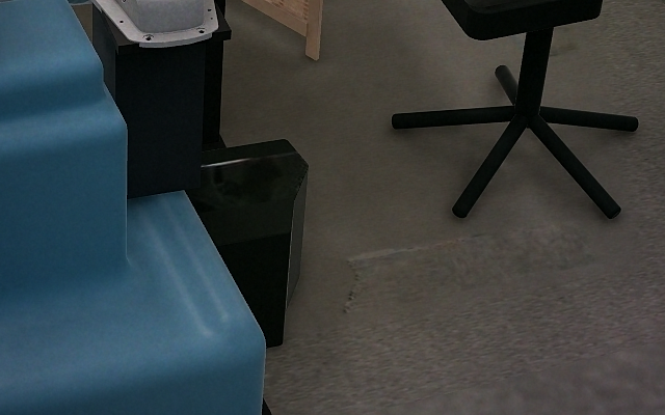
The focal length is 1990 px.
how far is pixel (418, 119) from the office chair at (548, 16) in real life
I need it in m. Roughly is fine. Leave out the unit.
0.5

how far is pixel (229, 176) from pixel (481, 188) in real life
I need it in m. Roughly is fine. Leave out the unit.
0.6

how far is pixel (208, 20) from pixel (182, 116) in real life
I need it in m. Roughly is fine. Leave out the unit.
0.2

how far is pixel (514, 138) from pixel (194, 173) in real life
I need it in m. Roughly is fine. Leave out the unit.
0.9

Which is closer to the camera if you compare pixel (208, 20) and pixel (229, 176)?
pixel (208, 20)

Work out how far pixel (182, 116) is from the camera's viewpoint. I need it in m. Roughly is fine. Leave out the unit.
3.1

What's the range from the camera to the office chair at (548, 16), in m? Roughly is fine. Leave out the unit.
3.6

